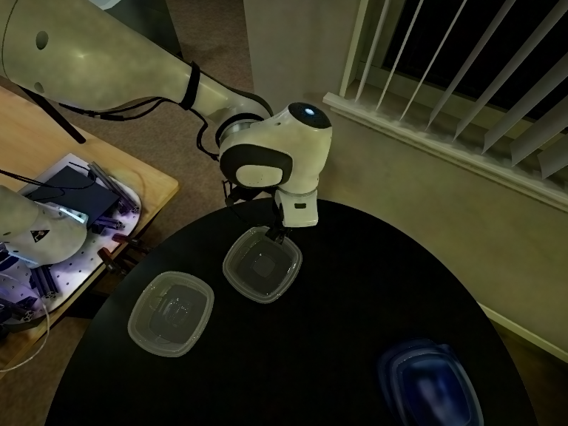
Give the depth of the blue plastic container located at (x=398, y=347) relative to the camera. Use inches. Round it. about 22 in
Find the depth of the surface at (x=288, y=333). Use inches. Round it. about 23 in
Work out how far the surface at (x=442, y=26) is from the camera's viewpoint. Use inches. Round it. about 25 in
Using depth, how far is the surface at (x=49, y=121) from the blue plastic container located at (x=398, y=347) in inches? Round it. about 58 in
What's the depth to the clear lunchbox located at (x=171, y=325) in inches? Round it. about 23 in
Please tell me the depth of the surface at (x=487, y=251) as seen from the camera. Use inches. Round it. about 37 in
